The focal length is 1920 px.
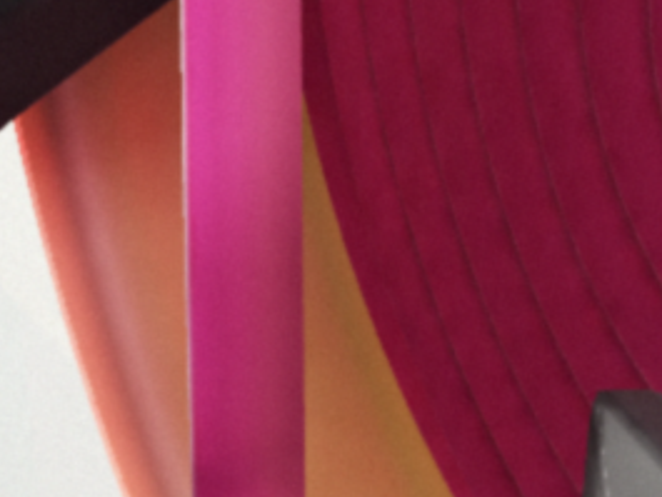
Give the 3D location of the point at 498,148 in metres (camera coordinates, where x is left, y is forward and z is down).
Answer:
(-0.012, 0.140, -0.007)

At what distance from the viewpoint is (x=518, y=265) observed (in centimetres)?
14.3

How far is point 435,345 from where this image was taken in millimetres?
156

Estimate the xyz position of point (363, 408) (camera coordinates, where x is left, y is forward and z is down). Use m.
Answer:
(-0.003, 0.191, 0.016)

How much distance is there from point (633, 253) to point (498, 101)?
1.7cm

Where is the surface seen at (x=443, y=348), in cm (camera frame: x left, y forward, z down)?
(-0.9, 15.5, 0.8)

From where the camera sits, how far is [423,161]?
15.1 cm

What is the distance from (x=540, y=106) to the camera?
134 mm

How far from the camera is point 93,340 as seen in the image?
185 mm

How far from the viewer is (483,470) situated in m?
0.15

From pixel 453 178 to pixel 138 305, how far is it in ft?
0.16

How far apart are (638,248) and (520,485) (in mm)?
28

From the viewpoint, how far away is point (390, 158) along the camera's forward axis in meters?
0.16

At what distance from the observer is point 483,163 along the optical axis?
0.470 ft

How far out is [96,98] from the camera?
0.608ft
